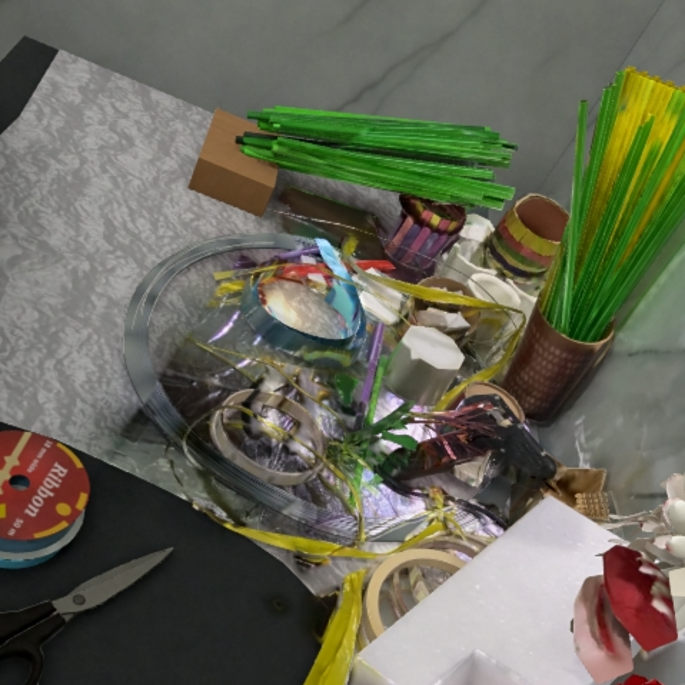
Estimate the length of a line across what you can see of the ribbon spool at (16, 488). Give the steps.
True size ≈ 8.1 cm
Edge pixels: (16, 430), (16, 567)
Size in pixels = 567 - 430 = 137 px
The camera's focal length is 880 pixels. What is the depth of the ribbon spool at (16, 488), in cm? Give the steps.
Distance from the camera = focal length * true size / size in pixels = 880 * 8.1 / 137 = 52.0 cm
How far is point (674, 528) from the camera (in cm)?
36.6
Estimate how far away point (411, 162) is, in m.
0.82
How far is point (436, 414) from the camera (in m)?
0.66
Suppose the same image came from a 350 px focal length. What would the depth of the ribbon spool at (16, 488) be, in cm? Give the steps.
Distance from the camera = focal length * true size / size in pixels = 350 * 8.1 / 137 = 20.7 cm
